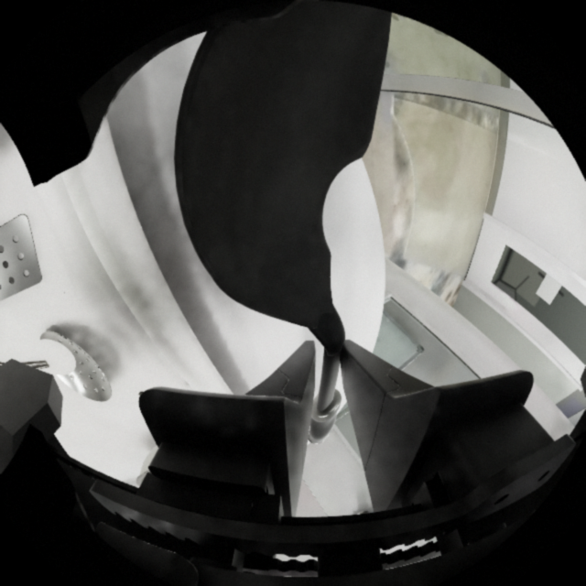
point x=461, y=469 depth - 2.8 centimeters
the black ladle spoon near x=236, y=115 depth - 4.5 centimeters
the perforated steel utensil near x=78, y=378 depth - 10.4 centimeters
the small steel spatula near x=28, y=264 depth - 6.3 centimeters
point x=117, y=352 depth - 11.2 centimeters
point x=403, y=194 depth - 121.9 centimeters
